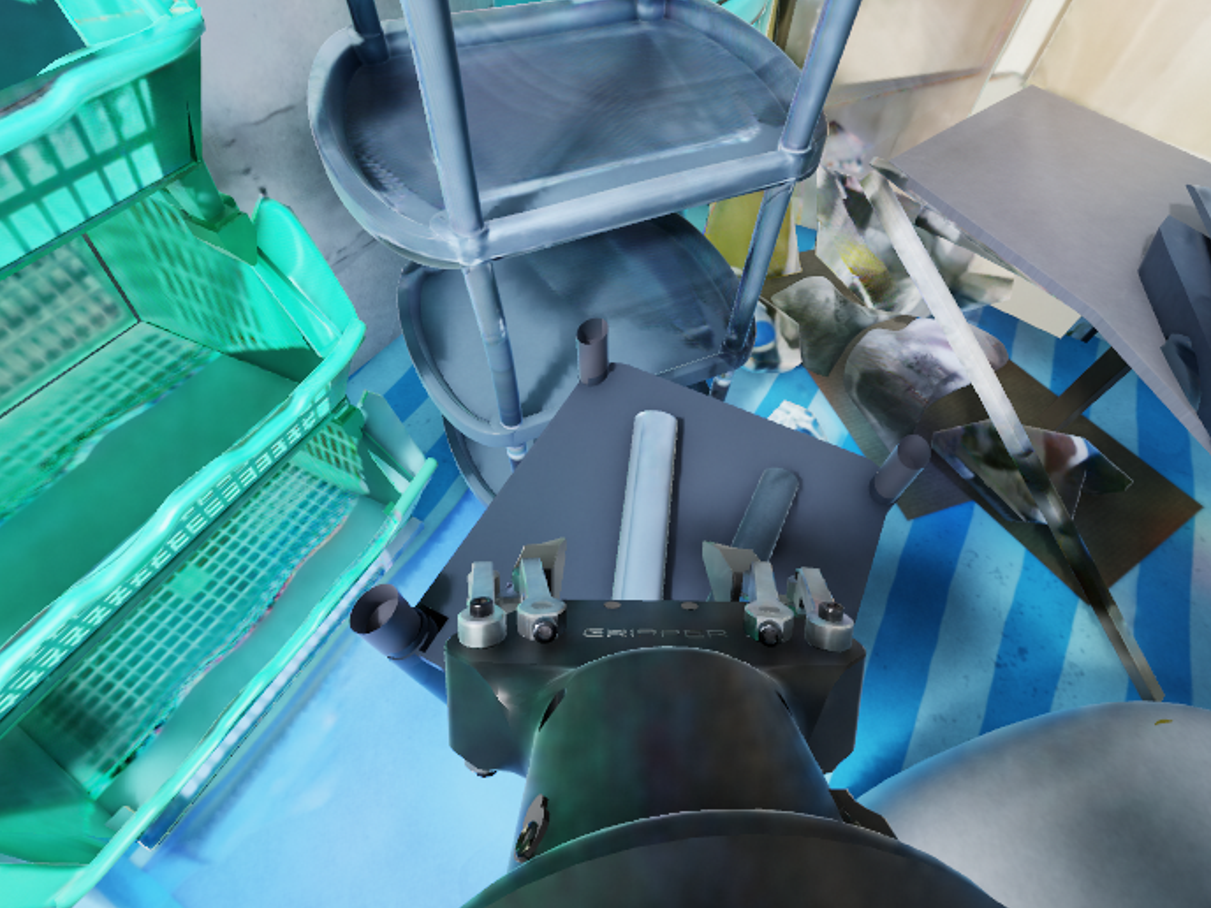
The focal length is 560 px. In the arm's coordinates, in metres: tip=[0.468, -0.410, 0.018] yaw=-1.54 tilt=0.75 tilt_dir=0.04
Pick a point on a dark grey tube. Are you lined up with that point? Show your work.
Dark grey tube: pixel (752, 530)
Spot straight below the gripper: (625, 627)
Error right in the picture ~ 0.084 m
Error up in the picture ~ 0.066 m
Picture right, in the arm's axes = (cos(yaw), sin(yaw)) = (cos(-1.54), sin(-1.54)) = (0.031, -1.000)
Picture up, in the arm's axes = (-sin(yaw), cos(yaw)) = (1.000, 0.031)
Move = error right * picture right + error up * picture up = 0.084 * (0.031, -1.000) + 0.066 * (1.000, 0.031) = (0.069, -0.082) m
Target = tip + move = (0.468, -0.410) + (0.069, -0.082) = (0.537, -0.492) m
Length of the move = sqrt(0.069**2 + (-0.082)**2) = 0.107 m
Lined up (within 0.02 m)? 0.107 >= 0.02, so no
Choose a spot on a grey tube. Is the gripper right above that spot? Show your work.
Grey tube: pixel (645, 490)
Spot straight below the gripper: (625, 627)
Error right in the picture ~ 0.013 m
Error up in the picture ~ 0.099 m
Picture right, in the arm's axes = (cos(yaw), sin(yaw)) = (cos(-1.54), sin(-1.54)) = (0.031, -1.000)
Picture up, in the arm's axes = (-sin(yaw), cos(yaw)) = (1.000, 0.031)
Move = error right * picture right + error up * picture up = 0.013 * (0.031, -1.000) + 0.099 * (1.000, 0.031) = (0.099, -0.010) m
Target = tip + move = (0.468, -0.410) + (0.099, -0.010) = (0.567, -0.420) m
Length of the move = sqrt(0.099**2 + (-0.010)**2) = 0.100 m
Lined up (within 0.02 m)? 0.100 >= 0.02, so no
